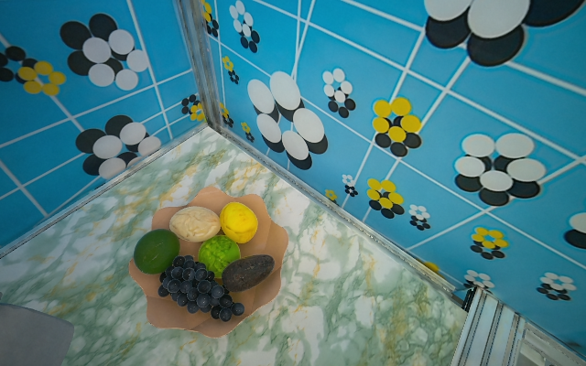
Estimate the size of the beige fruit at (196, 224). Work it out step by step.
Physical size ≈ 8.5 cm
Edge pixels: (169, 224), (220, 224)
Apparent size = 220 − 169 = 51 px
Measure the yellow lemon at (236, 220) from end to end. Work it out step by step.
Physical size ≈ 7.3 cm
Edge pixels: (223, 207), (252, 236)
Apparent size = √((252 − 223)² + (236 − 207)²) = 41 px
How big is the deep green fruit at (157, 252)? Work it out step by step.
Physical size ≈ 7.0 cm
Edge pixels: (157, 228), (157, 274)
Apparent size = 274 − 228 = 46 px
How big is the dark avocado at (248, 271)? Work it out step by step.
Physical size ≈ 8.7 cm
Edge pixels: (223, 284), (273, 259)
Apparent size = √((273 − 223)² + (284 − 259)²) = 56 px
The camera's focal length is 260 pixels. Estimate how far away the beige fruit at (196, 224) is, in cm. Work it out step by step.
Distance from the camera = focal length × physical size / apparent size = 260 × 8.5 / 51 = 43.3 cm
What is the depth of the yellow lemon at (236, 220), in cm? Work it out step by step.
Distance from the camera = focal length × physical size / apparent size = 260 × 7.3 / 41 = 46.3 cm
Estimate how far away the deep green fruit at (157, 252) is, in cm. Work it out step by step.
Distance from the camera = focal length × physical size / apparent size = 260 × 7.0 / 46 = 39.6 cm
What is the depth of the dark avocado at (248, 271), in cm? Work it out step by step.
Distance from the camera = focal length × physical size / apparent size = 260 × 8.7 / 56 = 40.4 cm
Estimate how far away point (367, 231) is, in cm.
59.8
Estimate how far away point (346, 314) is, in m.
0.453
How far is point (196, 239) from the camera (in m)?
0.430
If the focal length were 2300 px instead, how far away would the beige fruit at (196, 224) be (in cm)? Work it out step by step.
Distance from the camera = focal length × physical size / apparent size = 2300 × 8.5 / 51 = 383.3 cm
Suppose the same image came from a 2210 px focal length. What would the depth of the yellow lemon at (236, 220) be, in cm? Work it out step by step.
Distance from the camera = focal length × physical size / apparent size = 2210 × 7.3 / 41 = 393.5 cm
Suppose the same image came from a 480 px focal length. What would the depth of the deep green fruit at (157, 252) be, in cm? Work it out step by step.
Distance from the camera = focal length × physical size / apparent size = 480 × 7.0 / 46 = 73.0 cm
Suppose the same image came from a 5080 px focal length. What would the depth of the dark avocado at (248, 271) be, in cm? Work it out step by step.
Distance from the camera = focal length × physical size / apparent size = 5080 × 8.7 / 56 = 789.2 cm
